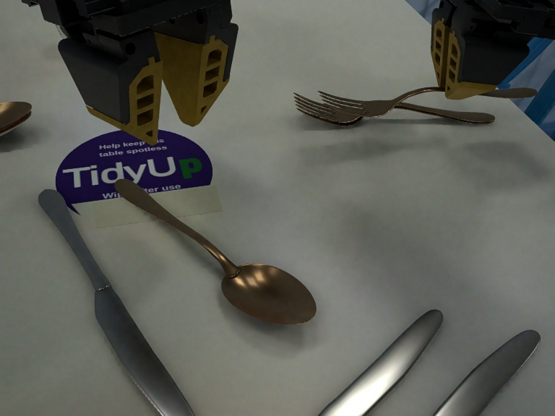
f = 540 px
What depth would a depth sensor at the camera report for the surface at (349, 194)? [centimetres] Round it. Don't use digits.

forty-four centimetres

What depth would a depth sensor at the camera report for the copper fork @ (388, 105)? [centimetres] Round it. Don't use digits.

forty-seven centimetres

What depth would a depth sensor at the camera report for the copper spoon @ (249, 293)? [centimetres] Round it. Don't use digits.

thirty-six centimetres

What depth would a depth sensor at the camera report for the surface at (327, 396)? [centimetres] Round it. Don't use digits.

thirty-one centimetres

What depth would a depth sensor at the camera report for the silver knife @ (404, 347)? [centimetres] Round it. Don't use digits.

thirty-three centimetres

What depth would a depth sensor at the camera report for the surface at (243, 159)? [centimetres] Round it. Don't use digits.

forty-six centimetres

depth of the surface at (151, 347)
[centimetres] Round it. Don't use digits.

thirty-two centimetres

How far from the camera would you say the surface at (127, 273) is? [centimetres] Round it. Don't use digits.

thirty-six centimetres

